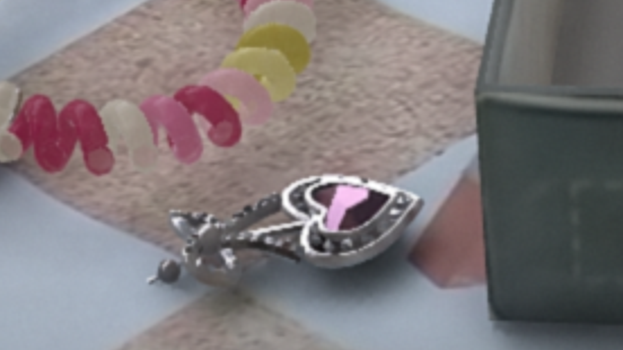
What's the depth to the spot at pixel (262, 170) in m? About 0.602m.
How far away does the spot at pixel (308, 80) sit from the point where this was shot in m? About 0.622m.
How far apart, point to point, are the spot at pixel (262, 170) and the spot at pixel (39, 7) in m? About 0.060m.
Which is the more distant of the spot at pixel (549, 233) and the spot at pixel (39, 7)? The spot at pixel (39, 7).
Tell me how far into the scene the silver heart accessory near (335, 240) sits, measured from the camera. Answer in m. About 0.575m.
Estimate depth: the spot at pixel (48, 16). Answer in m. About 0.640m.
